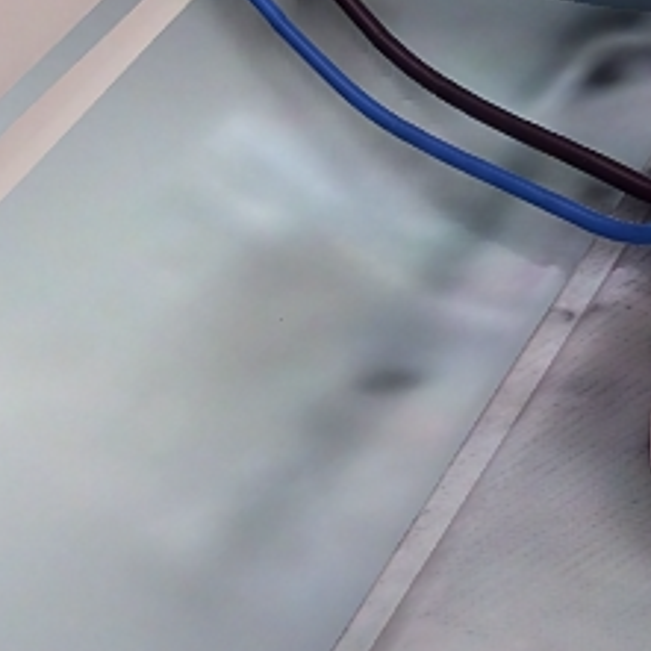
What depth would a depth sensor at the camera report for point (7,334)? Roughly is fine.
77 cm.
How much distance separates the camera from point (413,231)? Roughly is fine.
80 cm.
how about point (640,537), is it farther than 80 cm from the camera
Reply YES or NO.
NO.
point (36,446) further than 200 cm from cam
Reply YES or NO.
NO.
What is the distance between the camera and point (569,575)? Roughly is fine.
59 cm.
